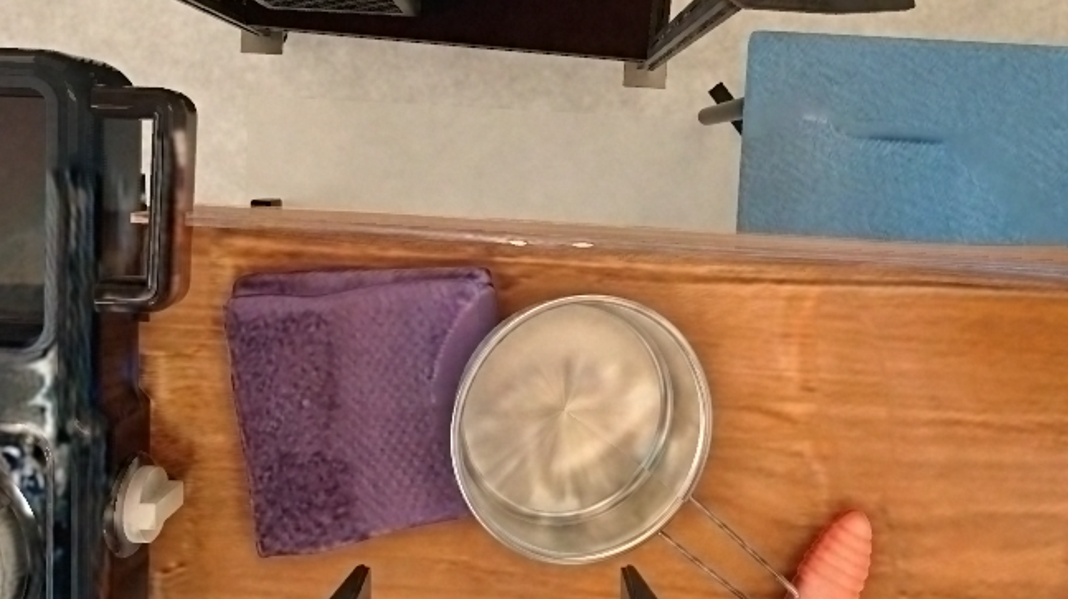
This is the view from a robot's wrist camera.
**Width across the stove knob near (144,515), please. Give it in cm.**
1.9 cm.

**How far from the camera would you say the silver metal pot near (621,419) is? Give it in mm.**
344 mm.

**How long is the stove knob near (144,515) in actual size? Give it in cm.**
2.8 cm.

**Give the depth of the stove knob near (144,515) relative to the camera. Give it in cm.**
32.2 cm.

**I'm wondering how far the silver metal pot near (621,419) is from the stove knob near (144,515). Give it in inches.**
7.2 in.

